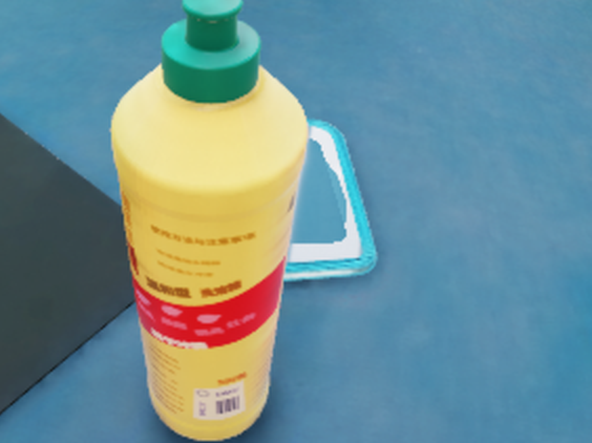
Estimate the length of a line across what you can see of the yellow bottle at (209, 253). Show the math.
Physical size ≈ 5.5 cm
Endpoints: (128, 251), (287, 255)
Apparent size = √((287 - 128)² + (255 - 251)²) = 159 px
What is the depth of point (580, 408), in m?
0.36
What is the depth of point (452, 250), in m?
0.43
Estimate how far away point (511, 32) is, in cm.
61.8
